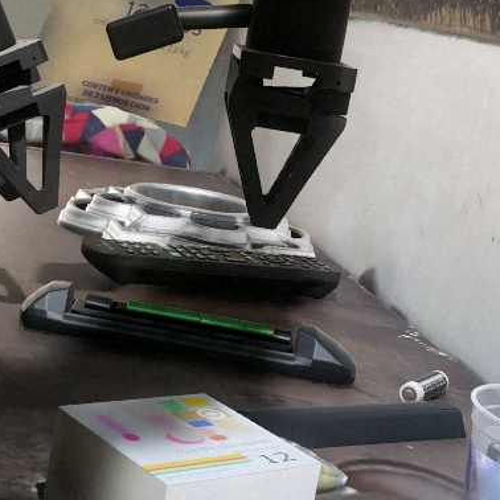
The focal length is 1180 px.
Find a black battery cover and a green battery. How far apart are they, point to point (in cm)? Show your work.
Black battery cover: at (418, 422), depth ≈ 68.4 cm
Green battery: at (146, 306), depth ≈ 77.2 cm
Gap in the image plane ≈ 17.0 cm
Depth gap = 77.2 - 68.4 = 8.8 cm
Straight-line distance = sqrt(gap in the image plane^2 + depth gap^2) = sqrt(17.0^2 + 8.8^2) = 19.1 cm
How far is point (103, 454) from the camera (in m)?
0.483
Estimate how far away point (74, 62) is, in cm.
156.9
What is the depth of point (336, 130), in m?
0.666
